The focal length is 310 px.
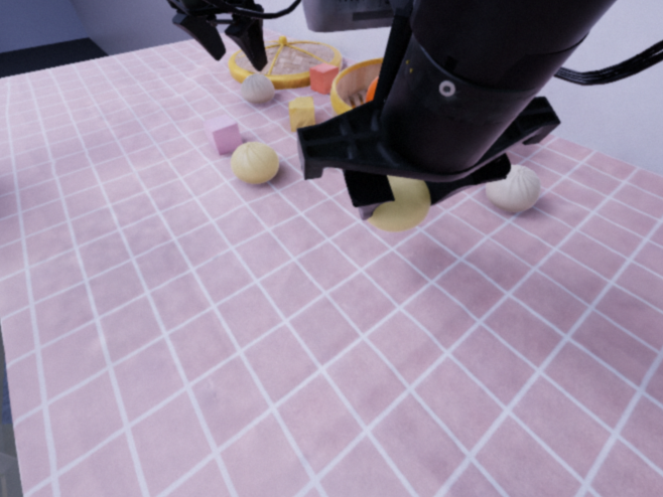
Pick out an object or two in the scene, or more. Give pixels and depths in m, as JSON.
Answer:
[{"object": "white bun", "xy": [260, 89], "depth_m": 0.474}, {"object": "yellow bun", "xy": [244, 161], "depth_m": 0.334}, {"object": "yellow cube", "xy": [304, 116], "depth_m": 0.415}, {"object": "pink cube", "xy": [226, 134], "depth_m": 0.382}]

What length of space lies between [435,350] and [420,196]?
0.368 ft

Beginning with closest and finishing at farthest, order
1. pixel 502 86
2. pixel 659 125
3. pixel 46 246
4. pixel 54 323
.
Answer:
pixel 502 86
pixel 54 323
pixel 46 246
pixel 659 125

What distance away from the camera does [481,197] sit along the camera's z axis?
0.332m

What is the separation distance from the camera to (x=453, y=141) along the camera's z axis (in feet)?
0.418

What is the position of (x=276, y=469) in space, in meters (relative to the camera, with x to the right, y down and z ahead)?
(-0.031, 0.127, 0.185)

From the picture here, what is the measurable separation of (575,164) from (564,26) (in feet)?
1.211

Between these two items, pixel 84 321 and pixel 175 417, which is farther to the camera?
pixel 84 321

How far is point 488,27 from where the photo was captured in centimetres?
8.6

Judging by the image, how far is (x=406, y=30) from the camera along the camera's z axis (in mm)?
125

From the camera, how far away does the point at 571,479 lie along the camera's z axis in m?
0.178

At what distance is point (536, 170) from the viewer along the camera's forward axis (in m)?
0.363

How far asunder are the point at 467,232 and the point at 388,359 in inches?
5.96

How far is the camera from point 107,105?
501 mm

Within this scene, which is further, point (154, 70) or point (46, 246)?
point (154, 70)

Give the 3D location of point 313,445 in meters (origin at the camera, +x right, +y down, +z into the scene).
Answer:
(-0.010, 0.118, 0.192)

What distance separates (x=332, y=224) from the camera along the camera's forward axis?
0.312 metres

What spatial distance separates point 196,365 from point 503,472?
204mm
